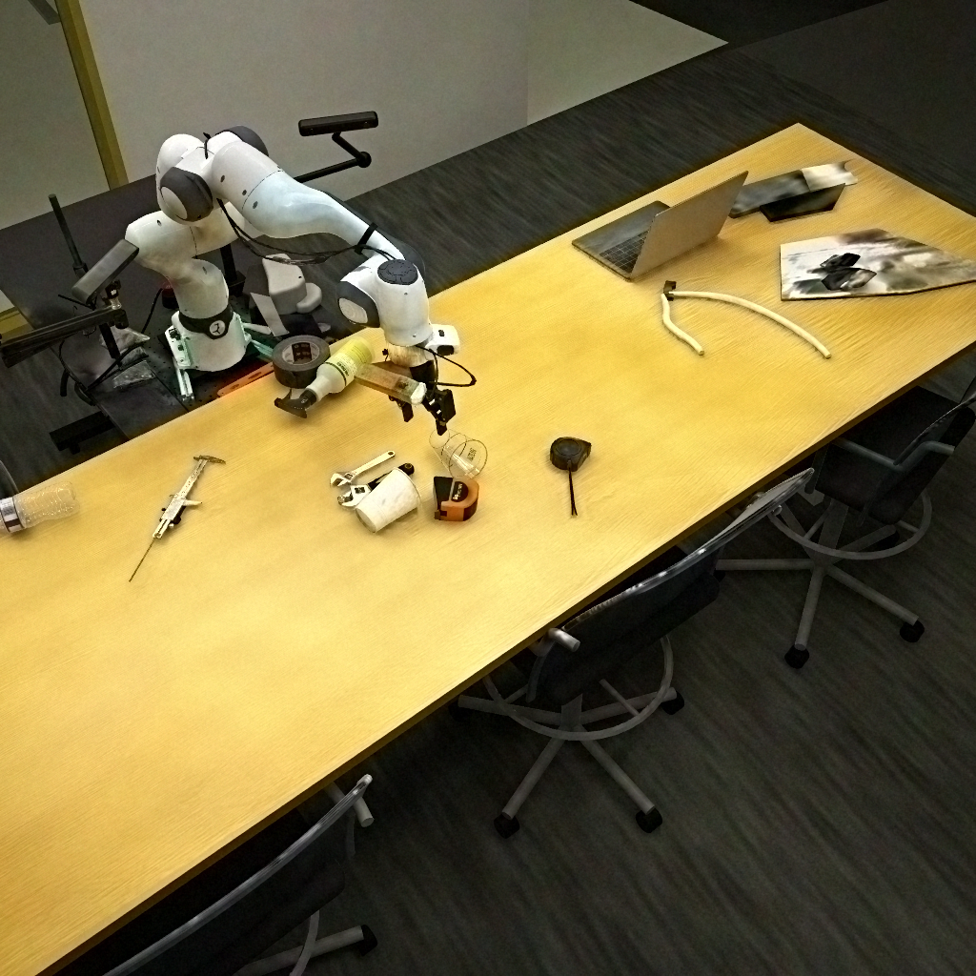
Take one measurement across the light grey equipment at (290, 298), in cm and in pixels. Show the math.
True size ≈ 19.4 cm
Opposite edges: (244, 298), (322, 298)
Size in pixels = 322 - 244 = 78 px
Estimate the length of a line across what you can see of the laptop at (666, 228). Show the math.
True size ≈ 36.7 cm
Opposite edges: (598, 261), (737, 195)
Size in pixels = sqrt((737 - 598)^2 + (261 - 195)^2) = 154 px
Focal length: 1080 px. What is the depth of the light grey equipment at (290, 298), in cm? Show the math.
Depth = focal length * true size / size in pixels = 1080 * 19.4 / 78 = 268.6 cm
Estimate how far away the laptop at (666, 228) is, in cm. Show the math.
Depth = focal length * true size / size in pixels = 1080 * 36.7 / 154 = 257.4 cm
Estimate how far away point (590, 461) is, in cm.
217.9
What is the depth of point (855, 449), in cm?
238.1
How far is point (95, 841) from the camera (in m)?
1.621
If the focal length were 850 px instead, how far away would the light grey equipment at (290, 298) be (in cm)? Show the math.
Depth = focal length * true size / size in pixels = 850 * 19.4 / 78 = 211.4 cm
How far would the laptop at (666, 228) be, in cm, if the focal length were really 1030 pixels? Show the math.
Depth = focal length * true size / size in pixels = 1030 * 36.7 / 154 = 245.5 cm
